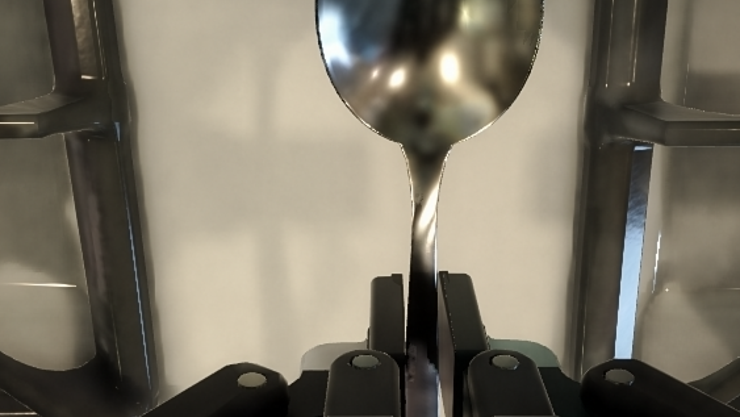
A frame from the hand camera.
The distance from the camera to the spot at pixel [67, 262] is 32.9 cm.
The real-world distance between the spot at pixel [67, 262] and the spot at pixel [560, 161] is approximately 18.1 cm.
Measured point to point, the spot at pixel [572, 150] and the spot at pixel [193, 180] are 12.0 cm apart.
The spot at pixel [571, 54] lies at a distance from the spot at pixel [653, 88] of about 2.6 cm.
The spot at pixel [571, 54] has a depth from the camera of 26.7 cm.
